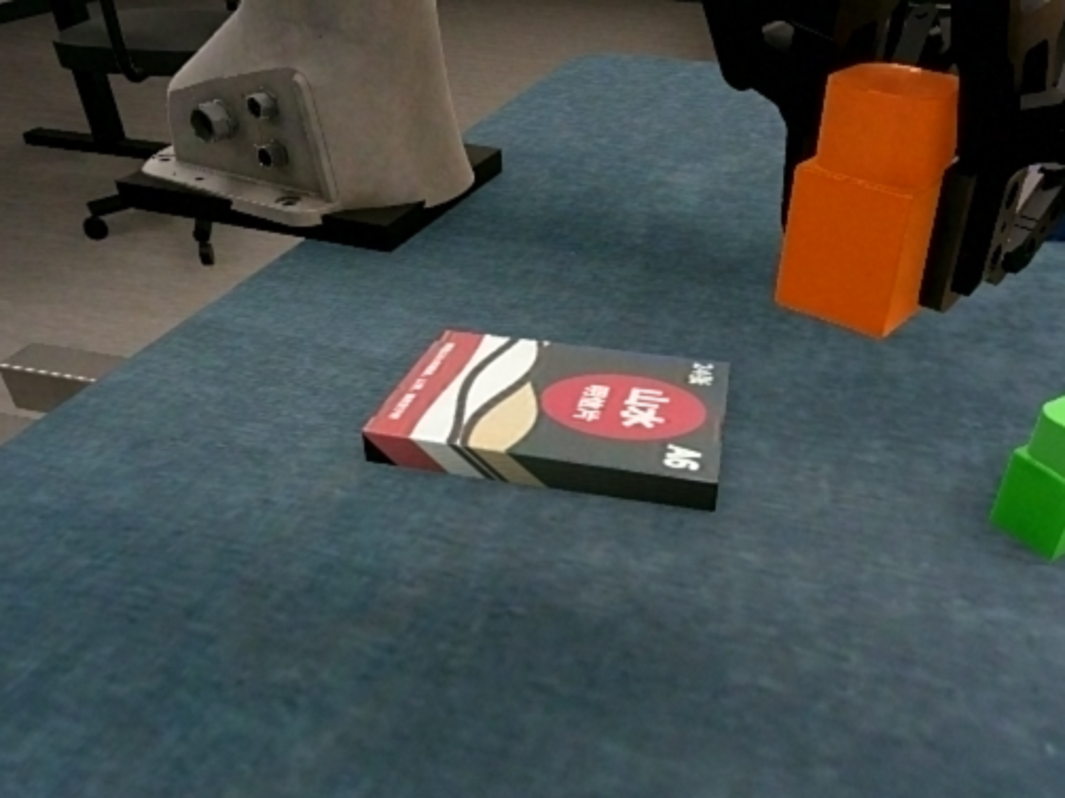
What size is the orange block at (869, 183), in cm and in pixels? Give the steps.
Actual size ≈ 6.1 cm
Edge pixels: (838, 323), (896, 63)
Size in the image = sqrt((896 - 838)^2 + (323 - 63)^2) = 266 px
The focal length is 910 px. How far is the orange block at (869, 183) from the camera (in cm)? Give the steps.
Distance = focal length * actual size / size in the image = 910 * 6.1 / 266 = 20.9 cm
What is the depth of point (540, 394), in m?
0.421
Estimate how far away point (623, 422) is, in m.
0.405
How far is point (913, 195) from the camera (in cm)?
20.4
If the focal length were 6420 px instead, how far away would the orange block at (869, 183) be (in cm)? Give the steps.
Distance = focal length * actual size / size in the image = 6420 * 6.1 / 266 = 147.2 cm
